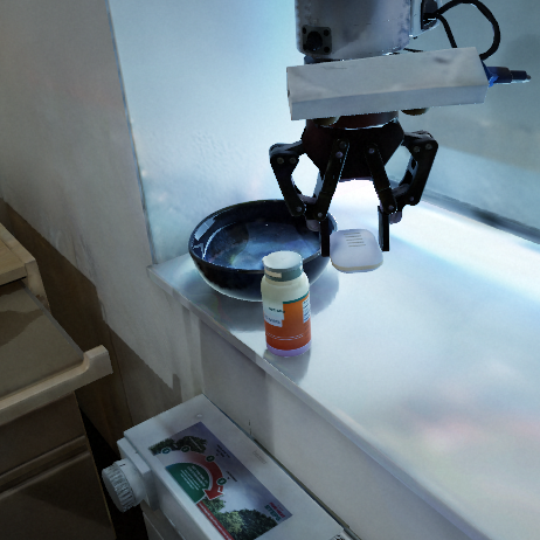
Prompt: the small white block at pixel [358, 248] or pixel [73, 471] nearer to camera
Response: The small white block at pixel [358, 248].

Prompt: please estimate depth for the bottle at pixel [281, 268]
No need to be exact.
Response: Maybe 27 inches.

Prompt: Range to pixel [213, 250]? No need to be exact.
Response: 36 inches from the camera.

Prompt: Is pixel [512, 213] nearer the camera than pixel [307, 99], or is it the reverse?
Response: Pixel [307, 99] sits closer.

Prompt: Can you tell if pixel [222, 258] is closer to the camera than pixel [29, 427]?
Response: yes

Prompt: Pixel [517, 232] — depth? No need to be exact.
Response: It's 33 inches away.

